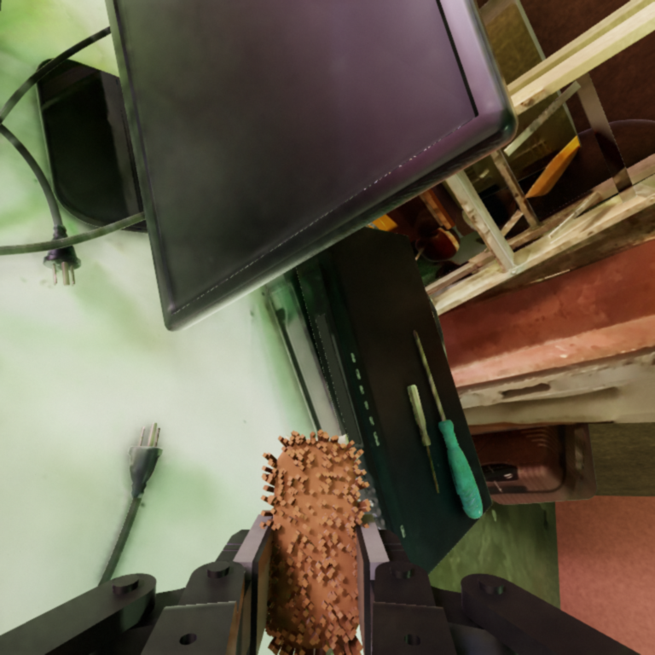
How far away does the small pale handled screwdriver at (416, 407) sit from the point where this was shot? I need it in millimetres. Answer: around 462 mm
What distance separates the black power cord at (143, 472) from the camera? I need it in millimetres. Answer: around 304 mm
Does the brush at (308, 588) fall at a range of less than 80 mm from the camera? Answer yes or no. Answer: no
